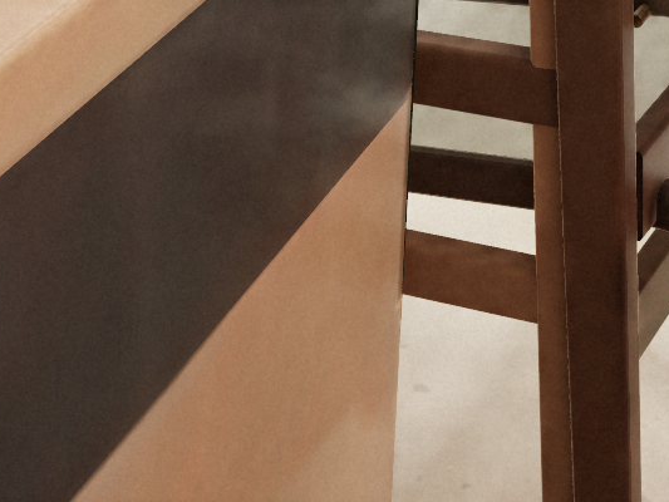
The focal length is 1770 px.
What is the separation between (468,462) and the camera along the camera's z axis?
1.551m

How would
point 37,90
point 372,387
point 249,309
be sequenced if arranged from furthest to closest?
1. point 372,387
2. point 249,309
3. point 37,90

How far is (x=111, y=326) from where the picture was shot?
0.648 meters

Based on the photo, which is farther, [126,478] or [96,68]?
[126,478]

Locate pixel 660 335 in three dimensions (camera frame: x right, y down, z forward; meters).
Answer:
(0.315, 0.082, 1.716)

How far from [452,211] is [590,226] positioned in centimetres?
85.4

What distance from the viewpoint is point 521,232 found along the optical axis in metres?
1.860

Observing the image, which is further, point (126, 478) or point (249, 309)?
point (249, 309)

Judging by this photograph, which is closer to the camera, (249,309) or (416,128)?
(249,309)

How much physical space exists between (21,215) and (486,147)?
63.2 cm

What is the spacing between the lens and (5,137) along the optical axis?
549 mm

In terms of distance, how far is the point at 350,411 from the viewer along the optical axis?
949 mm

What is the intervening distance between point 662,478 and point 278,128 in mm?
883

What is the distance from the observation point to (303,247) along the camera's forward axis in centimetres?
81.8

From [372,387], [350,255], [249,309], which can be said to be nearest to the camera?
[249,309]

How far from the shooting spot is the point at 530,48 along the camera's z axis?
3.363 ft

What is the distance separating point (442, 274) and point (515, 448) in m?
0.487

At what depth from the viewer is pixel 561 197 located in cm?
103.9

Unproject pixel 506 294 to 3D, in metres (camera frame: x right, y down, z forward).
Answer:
(0.107, 0.027, 1.101)

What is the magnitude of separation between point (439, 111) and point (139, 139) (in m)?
0.654

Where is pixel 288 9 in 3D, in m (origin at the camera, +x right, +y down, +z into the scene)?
(-0.019, -0.100, 0.732)

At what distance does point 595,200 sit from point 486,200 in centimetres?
11.3

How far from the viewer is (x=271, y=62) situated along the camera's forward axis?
729 millimetres
